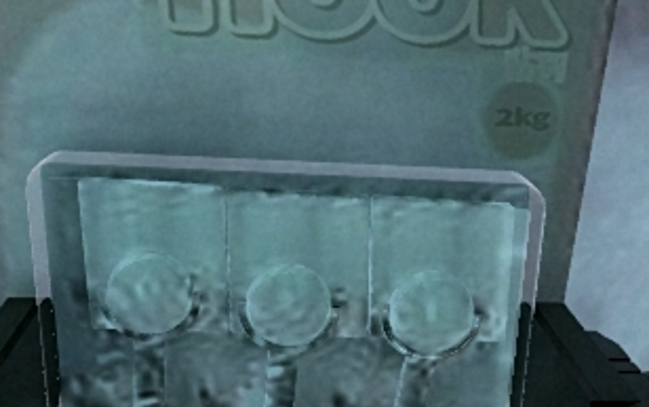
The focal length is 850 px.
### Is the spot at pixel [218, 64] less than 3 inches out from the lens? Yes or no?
No.

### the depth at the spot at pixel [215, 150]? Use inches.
5.5

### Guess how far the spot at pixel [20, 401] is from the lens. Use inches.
4.9

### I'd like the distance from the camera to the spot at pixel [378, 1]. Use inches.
5.3

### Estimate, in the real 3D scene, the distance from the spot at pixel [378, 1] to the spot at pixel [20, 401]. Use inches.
3.2

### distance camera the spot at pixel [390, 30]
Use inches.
5.3

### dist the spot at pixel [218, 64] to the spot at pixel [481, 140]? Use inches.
1.8

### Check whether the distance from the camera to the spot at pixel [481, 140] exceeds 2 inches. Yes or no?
Yes.

